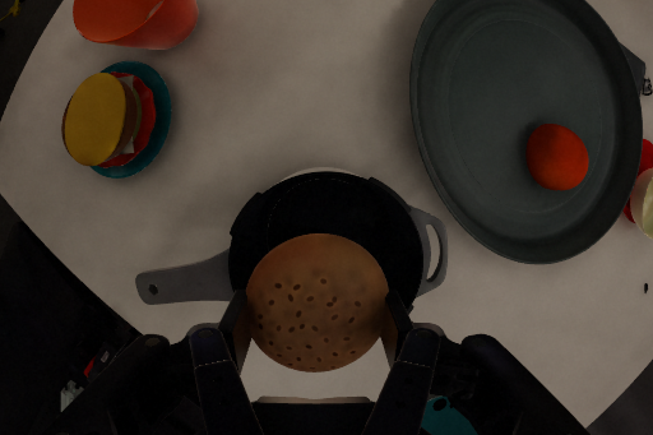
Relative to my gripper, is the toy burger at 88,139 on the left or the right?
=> left
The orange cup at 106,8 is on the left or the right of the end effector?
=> left
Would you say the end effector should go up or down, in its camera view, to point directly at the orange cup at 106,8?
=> up
